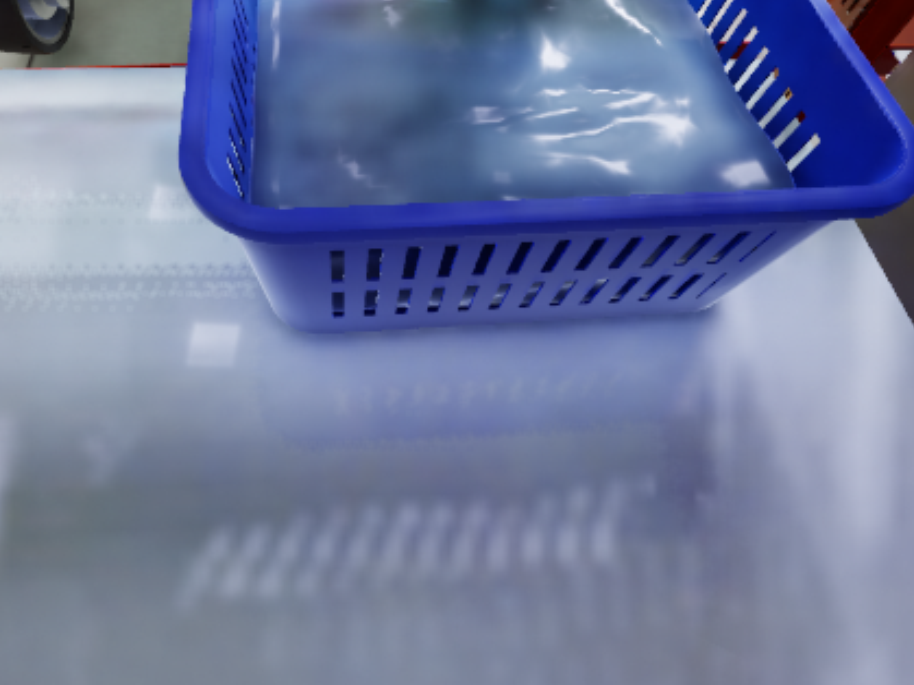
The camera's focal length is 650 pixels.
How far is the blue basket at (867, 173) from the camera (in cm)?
28.1
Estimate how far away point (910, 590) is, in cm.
29.1
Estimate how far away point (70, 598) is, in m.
0.275
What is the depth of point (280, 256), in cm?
26.7
